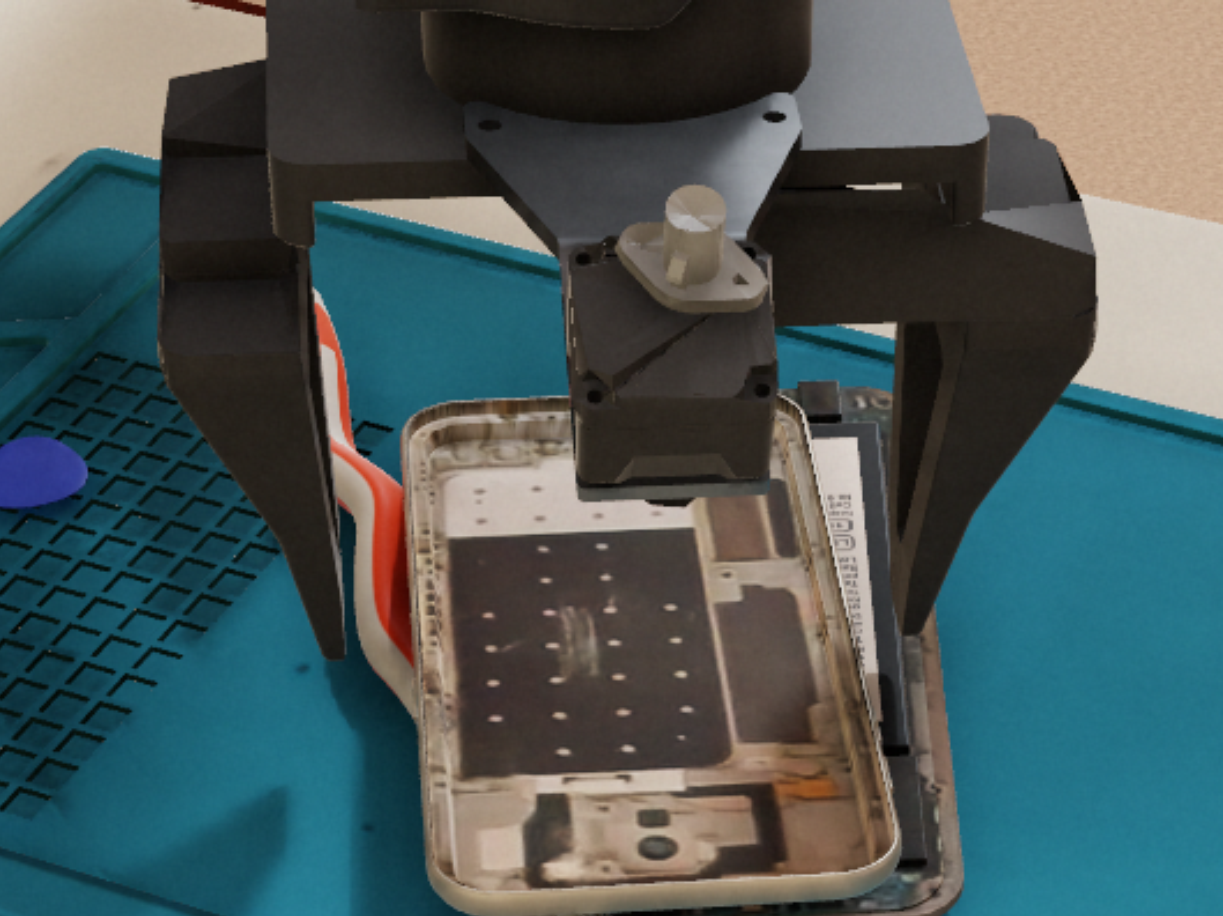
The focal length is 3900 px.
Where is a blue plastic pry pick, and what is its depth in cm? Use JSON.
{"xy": [10, 477], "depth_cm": 69.0}
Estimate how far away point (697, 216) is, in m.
0.48
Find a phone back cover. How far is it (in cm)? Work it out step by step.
Position in the image: (671, 750)
Endpoints: (414, 663), (857, 638)
Size in the image = √((857 − 414)² + (663 − 638)²) = 444 px
Actual size ≈ 7.1 cm
Depth = focal length × actual size ÷ size in the image = 3900 × 7.1 ÷ 444 = 62.4 cm
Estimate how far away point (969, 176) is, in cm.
55.5
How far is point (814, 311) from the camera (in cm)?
56.4
